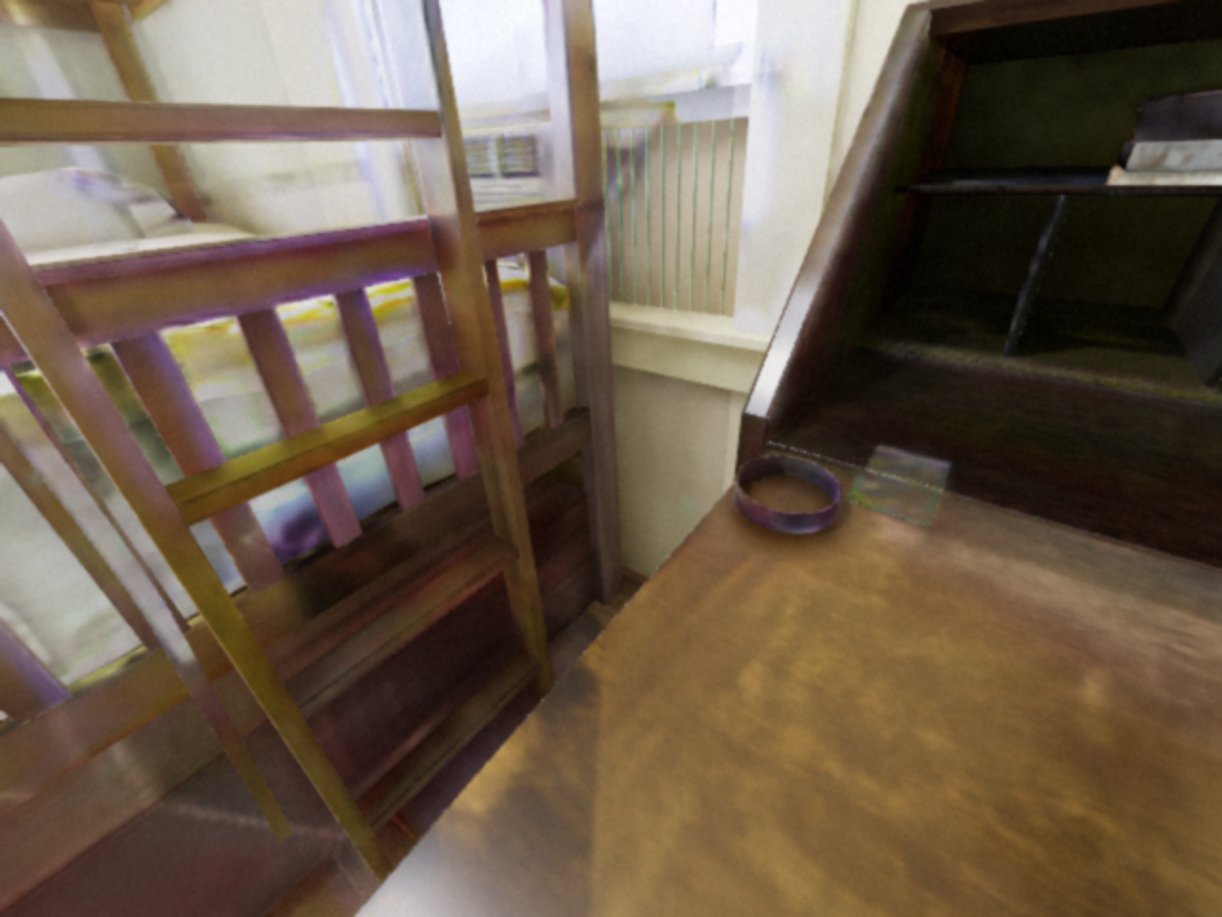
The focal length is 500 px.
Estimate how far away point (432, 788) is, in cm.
93.1
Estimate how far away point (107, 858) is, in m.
0.58
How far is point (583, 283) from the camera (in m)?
0.88
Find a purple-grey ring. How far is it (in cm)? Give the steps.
Location: (764, 516)
Endpoints: (735, 488), (840, 500)
Size in the image = √((840 - 735)² + (500 - 488)²) = 106 px
Real size ≈ 5.9 cm
Distance = focal length · real size / size in the image = 500 · 5.9 / 106 = 27.8 cm
